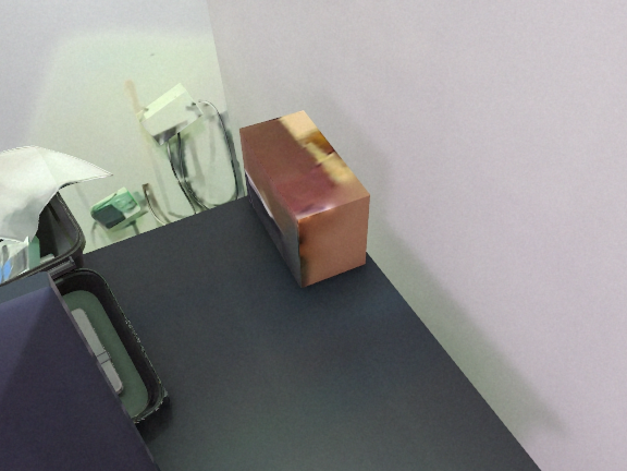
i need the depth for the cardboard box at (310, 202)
The cardboard box at (310, 202) sits about 76.1 cm away.

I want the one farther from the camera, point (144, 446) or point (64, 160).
Point (64, 160) sits farther back.

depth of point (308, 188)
It's about 77.9 cm away.

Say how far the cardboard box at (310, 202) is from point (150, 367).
The distance is about 26.8 cm.

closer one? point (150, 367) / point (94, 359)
That would be point (94, 359).

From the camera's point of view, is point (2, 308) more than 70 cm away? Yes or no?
No.

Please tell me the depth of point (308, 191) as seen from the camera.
Point (308, 191) sits about 77.5 cm away.

